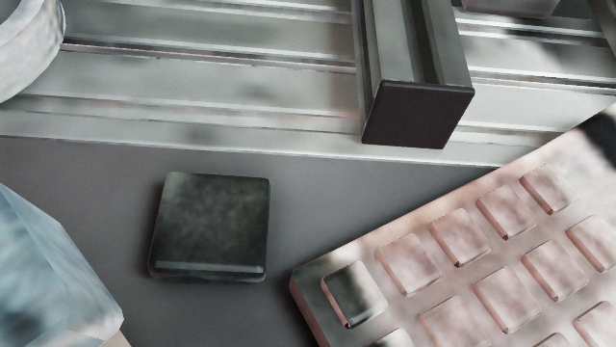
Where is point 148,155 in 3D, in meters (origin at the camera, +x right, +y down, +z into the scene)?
(-0.052, -0.006, 0.159)

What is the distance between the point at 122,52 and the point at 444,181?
0.415 ft

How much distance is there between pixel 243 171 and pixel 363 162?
4.1cm

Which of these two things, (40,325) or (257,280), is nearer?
(40,325)

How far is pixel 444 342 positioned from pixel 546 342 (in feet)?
0.087

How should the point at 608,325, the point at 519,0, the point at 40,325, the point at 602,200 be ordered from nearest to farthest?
the point at 40,325, the point at 608,325, the point at 602,200, the point at 519,0

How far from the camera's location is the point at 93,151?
0.157 meters

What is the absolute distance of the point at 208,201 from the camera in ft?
0.464

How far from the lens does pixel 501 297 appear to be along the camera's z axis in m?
0.127

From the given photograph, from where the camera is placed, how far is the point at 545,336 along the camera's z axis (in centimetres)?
12.6

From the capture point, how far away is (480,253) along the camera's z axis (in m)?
0.135

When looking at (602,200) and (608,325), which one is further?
(602,200)

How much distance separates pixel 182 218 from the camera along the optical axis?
0.451 feet

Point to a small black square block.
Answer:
(220, 235)

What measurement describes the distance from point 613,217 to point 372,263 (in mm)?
76

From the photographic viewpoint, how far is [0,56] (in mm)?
152

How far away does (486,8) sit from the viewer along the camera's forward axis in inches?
8.49

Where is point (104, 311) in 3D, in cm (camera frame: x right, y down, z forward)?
(-3.2, 2.2, 7.7)
